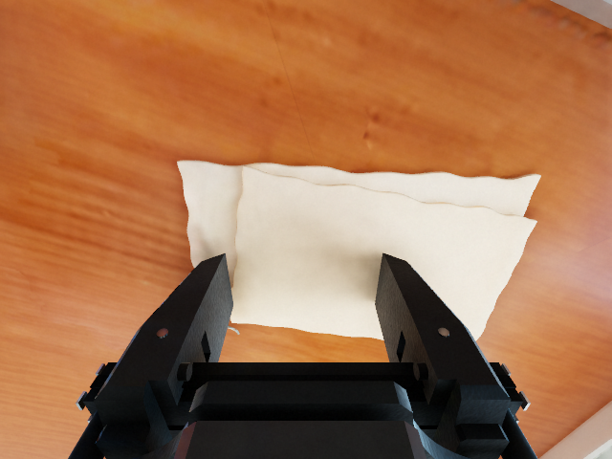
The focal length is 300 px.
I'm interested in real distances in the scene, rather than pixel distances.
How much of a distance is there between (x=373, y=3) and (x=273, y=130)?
1.66 inches

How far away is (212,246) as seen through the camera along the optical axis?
109 mm

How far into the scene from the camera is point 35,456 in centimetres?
18.0

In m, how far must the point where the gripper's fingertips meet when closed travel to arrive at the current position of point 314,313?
0.018

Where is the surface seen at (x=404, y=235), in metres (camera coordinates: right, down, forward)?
(0.035, 0.002, 0.105)

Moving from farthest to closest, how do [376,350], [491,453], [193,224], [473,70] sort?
[376,350]
[193,224]
[473,70]
[491,453]

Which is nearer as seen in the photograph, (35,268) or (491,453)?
(491,453)

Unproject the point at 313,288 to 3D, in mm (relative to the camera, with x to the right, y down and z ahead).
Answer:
(3, 23, 116)

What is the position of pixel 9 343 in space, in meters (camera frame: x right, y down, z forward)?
(-0.134, 0.052, 0.135)

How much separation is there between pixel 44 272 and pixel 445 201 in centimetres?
15.3

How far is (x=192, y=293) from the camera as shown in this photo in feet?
0.281

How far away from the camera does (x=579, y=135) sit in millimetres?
93

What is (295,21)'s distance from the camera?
3.12 inches

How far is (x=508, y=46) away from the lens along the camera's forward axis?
8.2 cm

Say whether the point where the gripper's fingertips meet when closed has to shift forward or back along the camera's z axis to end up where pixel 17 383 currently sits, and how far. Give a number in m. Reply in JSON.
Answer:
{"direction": "forward", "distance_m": 0.035}

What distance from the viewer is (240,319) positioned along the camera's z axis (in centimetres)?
12.5

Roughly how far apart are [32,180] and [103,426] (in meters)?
0.084

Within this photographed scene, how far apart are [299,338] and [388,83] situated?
0.351 ft

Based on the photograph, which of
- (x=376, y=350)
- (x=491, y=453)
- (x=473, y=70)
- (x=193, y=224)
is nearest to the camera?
(x=491, y=453)

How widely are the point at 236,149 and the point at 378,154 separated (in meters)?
0.045

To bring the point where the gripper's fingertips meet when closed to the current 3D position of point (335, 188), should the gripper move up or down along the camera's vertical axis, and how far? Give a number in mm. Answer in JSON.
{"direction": "up", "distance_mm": 32}

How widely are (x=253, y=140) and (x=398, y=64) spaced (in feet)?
0.155

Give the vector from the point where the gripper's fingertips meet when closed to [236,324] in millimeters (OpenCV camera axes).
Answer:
(-30, 23, 18)

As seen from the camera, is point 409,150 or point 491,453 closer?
point 491,453

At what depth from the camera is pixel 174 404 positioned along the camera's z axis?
0.217 ft

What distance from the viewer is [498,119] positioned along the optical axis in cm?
9.1

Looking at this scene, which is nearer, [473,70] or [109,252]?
[473,70]
